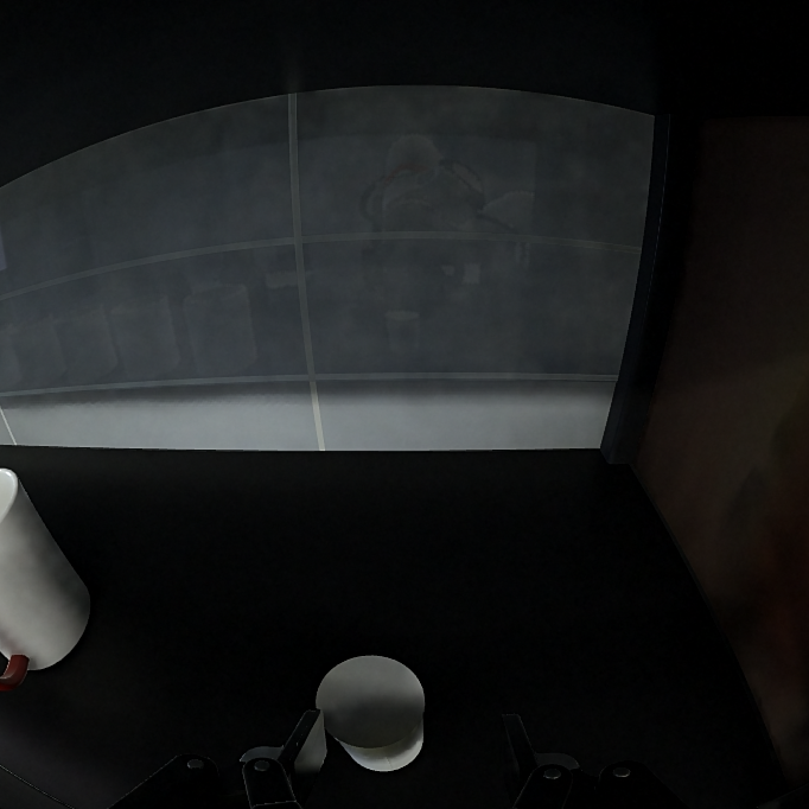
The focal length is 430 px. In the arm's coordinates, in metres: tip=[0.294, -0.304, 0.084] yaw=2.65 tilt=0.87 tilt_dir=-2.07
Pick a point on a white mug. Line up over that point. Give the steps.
White mug: pixel (44, 612)
Spot straight below the gripper: (414, 752)
Error right in the image ≈ -0.206 m
Error up in the image ≈ 0.021 m
Image right, in the arm's axes = (cos(yaw), sin(yaw)) = (cos(2.65), sin(2.65)) = (-0.882, 0.472)
Image up, in the arm's axes = (-sin(yaw), cos(yaw)) = (-0.472, -0.882)
Move = error right × image right + error up × image up = -0.206 × (-0.882, 0.472) + 0.021 × (-0.472, -0.882) = (0.172, -0.116) m
Target = tip + move = (0.294, -0.304) + (0.172, -0.116) = (0.466, -0.420) m
Distance to move = √(0.172² + (-0.116)²) = 0.207 m
Already lined up (within 0.02 m)? 0.207 ≥ 0.02, so no
